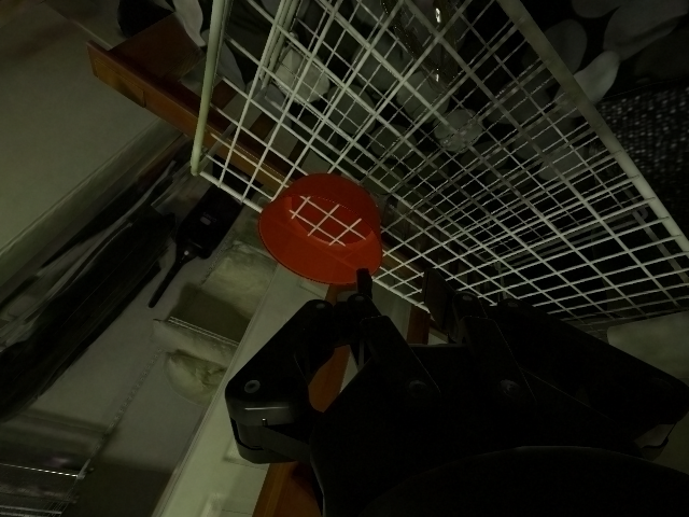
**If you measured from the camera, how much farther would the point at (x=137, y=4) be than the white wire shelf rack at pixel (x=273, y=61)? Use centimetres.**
81.8 cm

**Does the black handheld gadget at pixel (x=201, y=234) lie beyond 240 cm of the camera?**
no

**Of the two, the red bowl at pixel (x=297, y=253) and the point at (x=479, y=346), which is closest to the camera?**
the point at (x=479, y=346)

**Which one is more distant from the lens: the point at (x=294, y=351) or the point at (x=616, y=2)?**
the point at (x=616, y=2)

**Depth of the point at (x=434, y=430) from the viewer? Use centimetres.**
6.5 cm

